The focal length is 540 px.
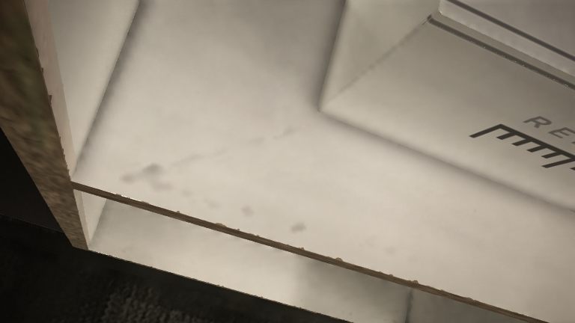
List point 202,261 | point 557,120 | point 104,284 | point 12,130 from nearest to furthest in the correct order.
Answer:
point 12,130, point 557,120, point 202,261, point 104,284

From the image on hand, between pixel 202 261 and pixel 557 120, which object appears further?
pixel 202 261

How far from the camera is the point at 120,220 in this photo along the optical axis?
1.449 feet

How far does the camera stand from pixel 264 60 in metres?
0.183

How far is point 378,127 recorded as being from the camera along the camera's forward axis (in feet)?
0.602

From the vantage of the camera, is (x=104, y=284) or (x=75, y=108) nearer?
(x=75, y=108)

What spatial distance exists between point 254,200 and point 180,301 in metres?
0.805

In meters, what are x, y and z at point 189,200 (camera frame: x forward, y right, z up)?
(0.164, -0.030, -0.012)

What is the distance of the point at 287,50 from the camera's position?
0.186 m

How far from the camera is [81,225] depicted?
265mm

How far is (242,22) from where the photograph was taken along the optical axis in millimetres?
183

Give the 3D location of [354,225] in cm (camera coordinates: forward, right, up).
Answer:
(18.0, 2.2, -2.1)

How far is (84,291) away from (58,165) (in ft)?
2.681

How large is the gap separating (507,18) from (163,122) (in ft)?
0.328

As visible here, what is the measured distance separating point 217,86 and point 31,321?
816mm

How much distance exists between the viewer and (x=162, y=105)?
16.8cm

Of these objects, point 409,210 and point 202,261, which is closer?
point 409,210

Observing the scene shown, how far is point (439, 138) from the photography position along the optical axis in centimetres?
17.9

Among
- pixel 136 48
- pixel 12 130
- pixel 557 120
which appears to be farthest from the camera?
pixel 136 48

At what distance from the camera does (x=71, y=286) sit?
875mm

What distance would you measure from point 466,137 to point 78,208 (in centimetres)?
14.7

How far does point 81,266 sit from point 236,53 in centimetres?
80.1

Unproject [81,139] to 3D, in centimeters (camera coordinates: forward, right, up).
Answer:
(14.9, -5.6, 0.6)
